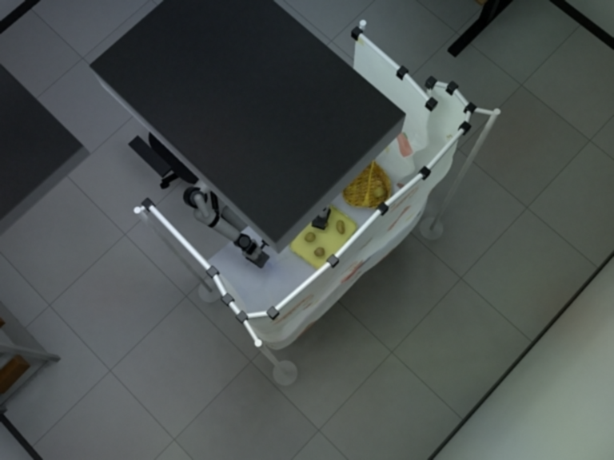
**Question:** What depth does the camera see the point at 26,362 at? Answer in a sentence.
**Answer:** It's about 12.8 feet away.

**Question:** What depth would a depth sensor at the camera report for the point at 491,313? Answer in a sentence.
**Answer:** The camera is 13.2 feet from the point at 491,313.

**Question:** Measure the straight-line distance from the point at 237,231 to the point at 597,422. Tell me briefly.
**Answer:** ~5.2 feet

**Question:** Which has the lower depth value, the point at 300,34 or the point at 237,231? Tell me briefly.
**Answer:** the point at 300,34

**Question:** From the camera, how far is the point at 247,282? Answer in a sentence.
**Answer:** It's about 11.0 feet away.

